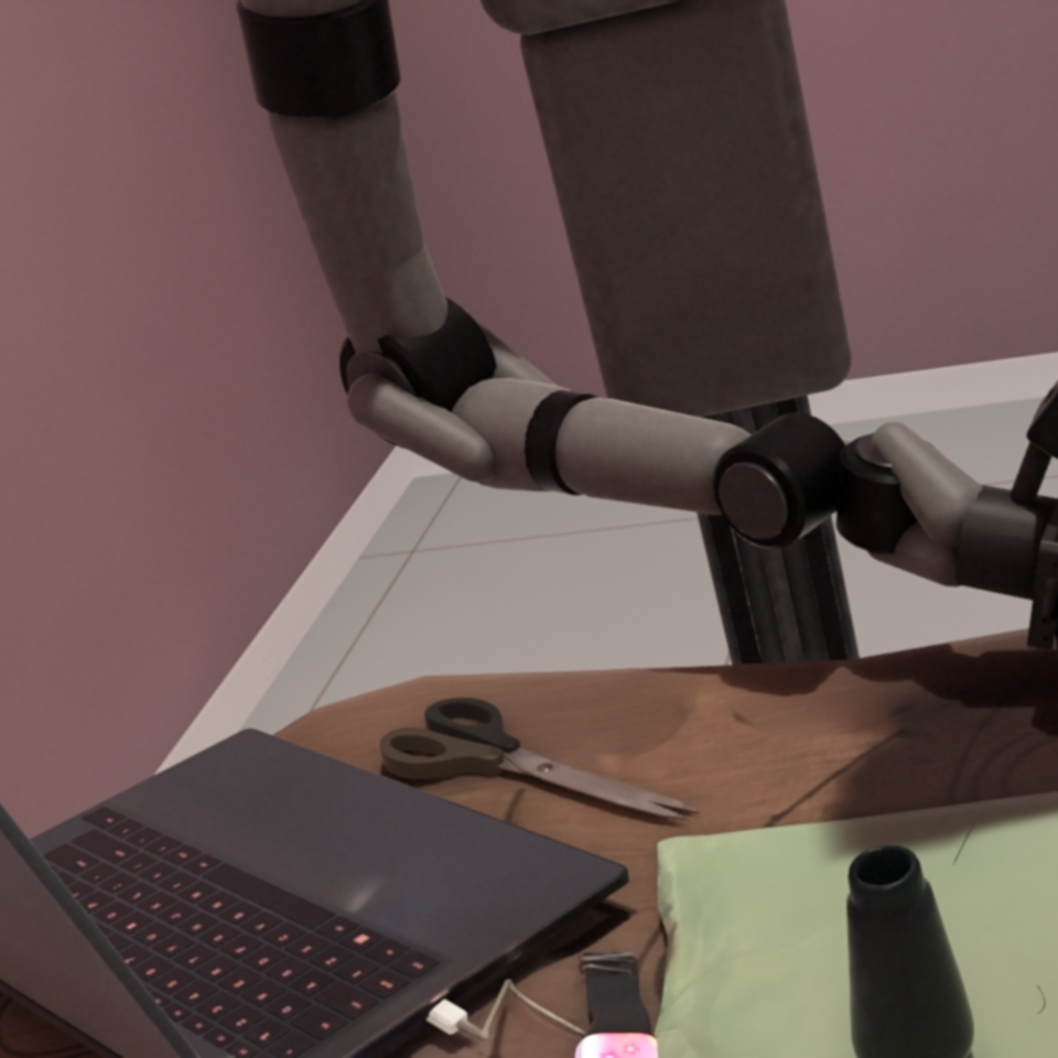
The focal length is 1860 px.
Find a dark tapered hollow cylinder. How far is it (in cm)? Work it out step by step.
Location: (885, 911)
Endpoints: (848, 954), (952, 950)
Size in the image = sqrt((952 - 848)^2 + (954 - 950)^2) = 104 px
Real size: about 4.1 cm
Distance from the camera = focal length * real size / size in the image = 1860 * 4.1 / 104 = 73.3 cm
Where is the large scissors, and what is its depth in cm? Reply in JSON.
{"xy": [473, 740], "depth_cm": 106.9}
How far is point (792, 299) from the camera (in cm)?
123.0
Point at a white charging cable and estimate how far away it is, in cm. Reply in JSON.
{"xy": [446, 1013], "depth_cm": 81.9}
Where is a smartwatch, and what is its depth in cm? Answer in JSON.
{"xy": [616, 1014], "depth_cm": 82.2}
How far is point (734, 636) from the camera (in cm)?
148.5
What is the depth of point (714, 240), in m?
1.213
